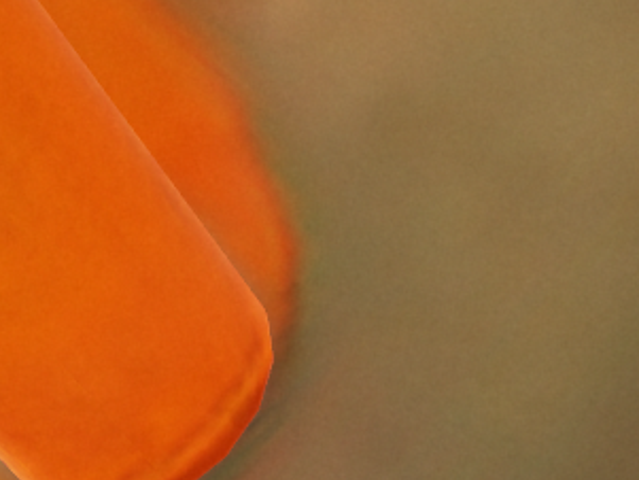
Q: In this image, is the spot at pixel (100, 404) over 52 cm away from the camera? (Y/N)
A: N
Q: Give the 3D distance separating the spot at pixel (100, 404) and the spot at pixel (83, 455).
A: 1.1 cm
Q: Need depth of the spot at pixel (45, 253) from the camera.
A: 25.3 cm
Q: What is the distance between the camera and the spot at pixel (60, 415)?
A: 27.1 cm
Q: I want to know how far the spot at pixel (83, 455) is from the camera.
A: 27.8 cm
